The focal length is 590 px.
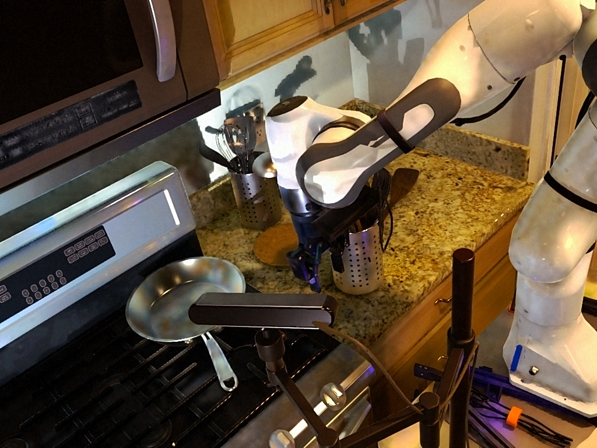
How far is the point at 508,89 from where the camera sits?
1.509 meters

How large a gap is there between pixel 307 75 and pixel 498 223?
0.710 metres

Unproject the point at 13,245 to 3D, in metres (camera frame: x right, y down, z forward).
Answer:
(-0.572, 0.044, 1.175)

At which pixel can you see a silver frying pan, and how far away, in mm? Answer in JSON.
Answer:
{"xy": [165, 301], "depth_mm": 1371}

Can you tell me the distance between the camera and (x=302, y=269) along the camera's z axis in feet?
3.331

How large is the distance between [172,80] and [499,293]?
117.2 centimetres

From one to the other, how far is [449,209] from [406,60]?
474mm

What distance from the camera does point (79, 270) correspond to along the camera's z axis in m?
1.256

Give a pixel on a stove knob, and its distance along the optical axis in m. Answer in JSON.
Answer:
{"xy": [331, 392], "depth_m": 1.090}

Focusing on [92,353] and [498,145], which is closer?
[92,353]

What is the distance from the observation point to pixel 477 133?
5.394 ft

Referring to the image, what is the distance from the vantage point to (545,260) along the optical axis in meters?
0.860

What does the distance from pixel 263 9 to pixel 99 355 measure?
0.836 m

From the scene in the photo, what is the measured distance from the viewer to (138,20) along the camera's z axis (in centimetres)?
89.7

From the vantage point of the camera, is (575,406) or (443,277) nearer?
(575,406)

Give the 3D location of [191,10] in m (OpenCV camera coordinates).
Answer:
(-0.174, -0.347, 0.954)

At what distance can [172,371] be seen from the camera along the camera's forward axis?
49.47 inches

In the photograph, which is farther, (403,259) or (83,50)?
(403,259)

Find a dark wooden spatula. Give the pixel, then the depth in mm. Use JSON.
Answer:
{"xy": [406, 175], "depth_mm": 1667}

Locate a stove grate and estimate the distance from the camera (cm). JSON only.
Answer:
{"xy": [184, 400], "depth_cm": 113.3}

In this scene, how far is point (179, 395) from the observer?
1.154m
